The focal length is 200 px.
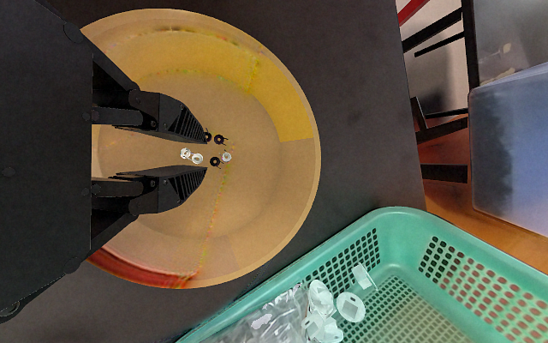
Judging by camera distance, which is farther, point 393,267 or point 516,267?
point 393,267

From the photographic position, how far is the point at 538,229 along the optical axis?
34.0cm

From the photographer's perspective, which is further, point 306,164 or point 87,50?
point 306,164

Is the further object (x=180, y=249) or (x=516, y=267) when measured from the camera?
(x=516, y=267)

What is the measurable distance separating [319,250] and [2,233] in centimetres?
25.1

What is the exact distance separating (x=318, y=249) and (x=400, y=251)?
143 mm

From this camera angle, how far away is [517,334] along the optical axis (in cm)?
20.8

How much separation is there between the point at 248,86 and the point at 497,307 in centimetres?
36.1

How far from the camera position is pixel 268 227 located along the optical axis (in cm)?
19.9

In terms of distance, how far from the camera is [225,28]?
0.145 m

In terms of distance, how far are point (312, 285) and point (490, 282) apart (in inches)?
7.70

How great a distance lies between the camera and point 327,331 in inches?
9.65

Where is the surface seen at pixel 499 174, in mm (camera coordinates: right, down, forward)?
(416, 6, 363)

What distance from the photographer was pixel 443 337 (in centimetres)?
24.3

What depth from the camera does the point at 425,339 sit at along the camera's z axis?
244mm

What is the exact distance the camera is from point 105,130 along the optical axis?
163 mm

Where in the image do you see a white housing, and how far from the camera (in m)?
[312,326], 0.250 m

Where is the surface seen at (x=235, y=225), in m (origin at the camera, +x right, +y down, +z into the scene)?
(-0.042, 0.058, 0.212)
